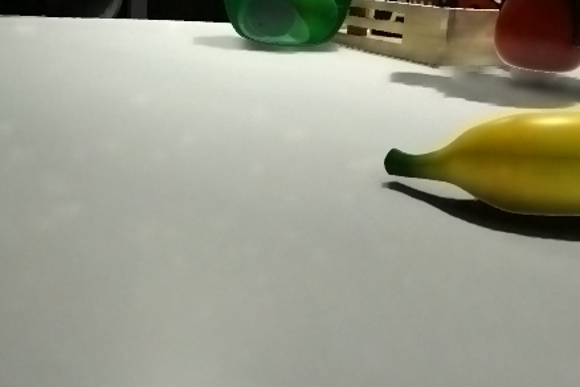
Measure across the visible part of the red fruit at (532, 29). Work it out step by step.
Actual size ≈ 6.1 cm
Edge pixels: (495, 29), (573, 29)
Size in the image = 573 - 495 = 78 px
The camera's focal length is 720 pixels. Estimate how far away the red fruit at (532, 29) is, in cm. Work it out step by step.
Distance from the camera = focal length * actual size / size in the image = 720 * 6.1 / 78 = 56.3 cm
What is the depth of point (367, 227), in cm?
24.1
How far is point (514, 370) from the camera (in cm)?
15.8
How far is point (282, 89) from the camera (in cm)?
49.9
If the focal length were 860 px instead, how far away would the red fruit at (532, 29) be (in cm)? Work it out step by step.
Distance from the camera = focal length * actual size / size in the image = 860 * 6.1 / 78 = 67.3 cm
